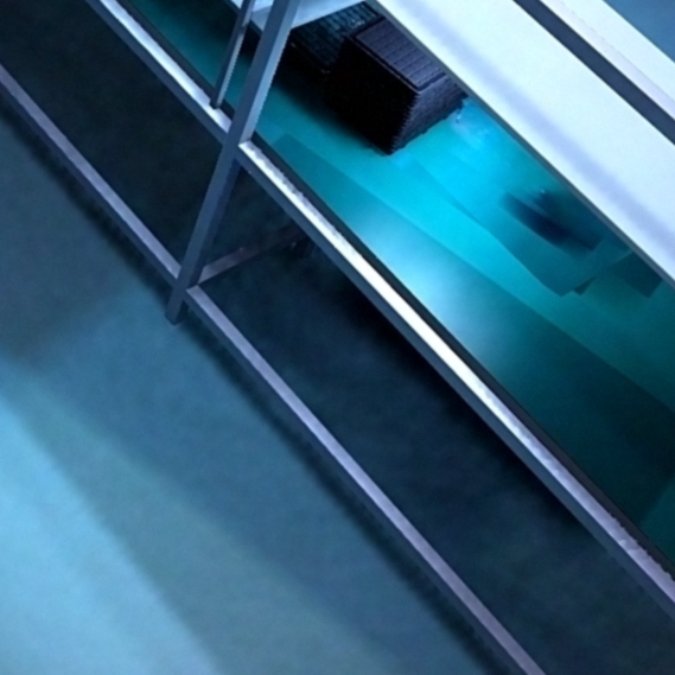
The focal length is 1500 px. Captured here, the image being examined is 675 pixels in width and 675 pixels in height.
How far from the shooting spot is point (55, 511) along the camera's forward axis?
3.377 m

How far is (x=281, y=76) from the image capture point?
342.4 centimetres

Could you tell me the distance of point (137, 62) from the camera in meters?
4.338

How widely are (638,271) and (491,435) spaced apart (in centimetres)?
70.4

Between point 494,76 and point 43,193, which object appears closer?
point 494,76

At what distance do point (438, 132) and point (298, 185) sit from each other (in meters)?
0.408

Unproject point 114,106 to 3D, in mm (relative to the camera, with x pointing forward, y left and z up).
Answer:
(4202, 632, 655)

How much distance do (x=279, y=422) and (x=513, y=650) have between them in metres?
0.797

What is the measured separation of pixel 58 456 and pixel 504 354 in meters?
1.077

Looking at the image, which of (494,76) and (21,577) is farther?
(21,577)

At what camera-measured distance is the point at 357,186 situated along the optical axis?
327.8 centimetres

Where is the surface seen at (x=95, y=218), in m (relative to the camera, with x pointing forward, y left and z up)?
(3.930, 0.639, 0.312)

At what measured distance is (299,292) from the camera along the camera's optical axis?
13.084ft

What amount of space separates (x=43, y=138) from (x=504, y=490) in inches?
58.78

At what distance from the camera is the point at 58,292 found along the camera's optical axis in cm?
374.8

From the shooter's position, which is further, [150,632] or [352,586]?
[352,586]

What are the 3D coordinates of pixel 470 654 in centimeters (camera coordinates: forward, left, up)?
(348.3, -30.2, -72.0)

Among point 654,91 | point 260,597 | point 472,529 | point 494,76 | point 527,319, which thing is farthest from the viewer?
point 472,529

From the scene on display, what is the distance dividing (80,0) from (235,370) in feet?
4.518

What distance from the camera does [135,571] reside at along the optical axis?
3.351m

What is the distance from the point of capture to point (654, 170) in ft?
9.134

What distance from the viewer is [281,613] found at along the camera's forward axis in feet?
11.148

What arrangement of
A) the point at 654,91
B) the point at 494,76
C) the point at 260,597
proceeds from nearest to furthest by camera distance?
the point at 654,91 → the point at 494,76 → the point at 260,597
